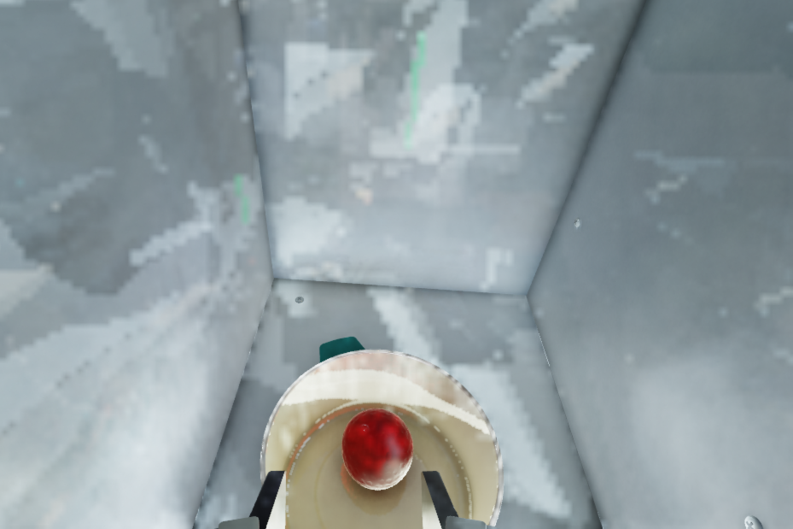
Compared with the fingertips, the red fruit sits off to the side by 17 mm right.
The TCP reaches the spot at pixel column 668, row 35 after a tool-frame translation of 164 mm right, 200 mm up and 69 mm forward.
Lining my fingers up with the spot at pixel column 769, row 140 takes a sideways move of 157 mm right.
The straight-line distance between the gripper tips and the spot at pixel column 659, row 479 is 159 mm.
Along where the gripper points, the separation between its tips and the spot at pixel column 769, row 140 is 8 mm.
Along the gripper's pointing direction, the red fruit lies ahead of the fingertips by 84 mm.
